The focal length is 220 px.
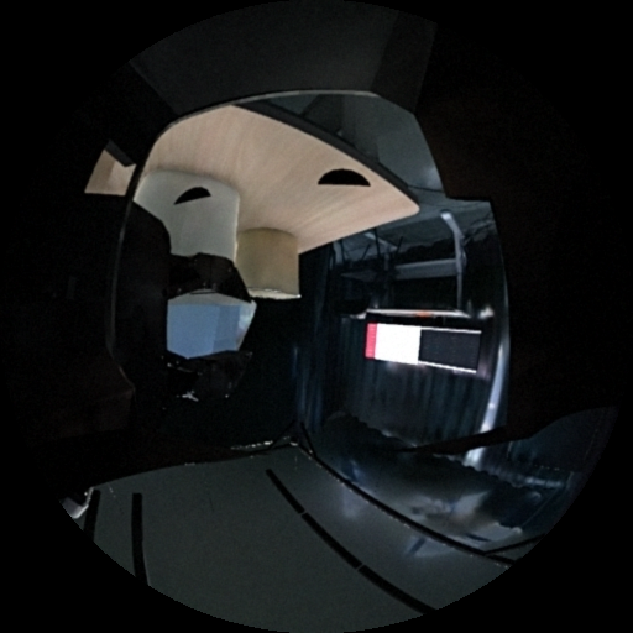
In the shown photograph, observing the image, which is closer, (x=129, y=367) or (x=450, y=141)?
(x=450, y=141)

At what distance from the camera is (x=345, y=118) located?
8.36 inches

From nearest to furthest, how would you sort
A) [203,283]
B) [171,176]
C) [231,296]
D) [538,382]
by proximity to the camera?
1. [538,382]
2. [203,283]
3. [231,296]
4. [171,176]

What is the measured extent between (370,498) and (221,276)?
1.714 metres

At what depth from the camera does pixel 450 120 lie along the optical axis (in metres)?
0.014

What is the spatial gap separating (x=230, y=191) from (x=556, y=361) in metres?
0.317

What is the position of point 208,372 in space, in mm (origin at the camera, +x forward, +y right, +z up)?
(125, -69, -36)

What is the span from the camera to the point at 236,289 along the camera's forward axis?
0.563 ft

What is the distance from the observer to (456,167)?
0.64 inches

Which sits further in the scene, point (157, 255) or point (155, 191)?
point (155, 191)

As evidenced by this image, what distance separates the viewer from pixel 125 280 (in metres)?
0.050

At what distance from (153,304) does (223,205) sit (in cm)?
22.5

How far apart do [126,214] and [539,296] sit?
0.047m

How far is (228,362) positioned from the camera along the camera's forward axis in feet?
0.506

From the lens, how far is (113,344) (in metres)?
0.020

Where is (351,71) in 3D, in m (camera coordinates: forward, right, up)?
(0.016, 0.005, 0.035)

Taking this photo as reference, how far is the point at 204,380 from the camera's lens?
0.119m

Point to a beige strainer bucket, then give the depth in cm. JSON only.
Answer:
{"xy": [272, 247], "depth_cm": 40.3}
